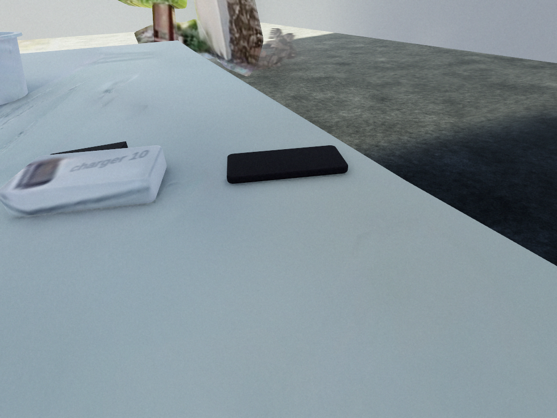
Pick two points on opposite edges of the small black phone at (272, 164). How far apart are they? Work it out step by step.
True span: about 13.8 cm
Edges: (226, 169), (343, 158)
Apparent span = sqrt((343 - 226)^2 + (169 - 158)^2) = 118 px
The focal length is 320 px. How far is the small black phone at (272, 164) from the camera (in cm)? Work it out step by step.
Depth = focal length * true span / apparent span = 320 * 13.8 / 118 = 37.4 cm
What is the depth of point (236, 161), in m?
0.384
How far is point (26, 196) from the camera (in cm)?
30.6
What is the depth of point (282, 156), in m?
0.390
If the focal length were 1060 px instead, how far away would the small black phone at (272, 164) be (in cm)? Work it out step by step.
Depth = focal length * true span / apparent span = 1060 * 13.8 / 118 = 124.0 cm
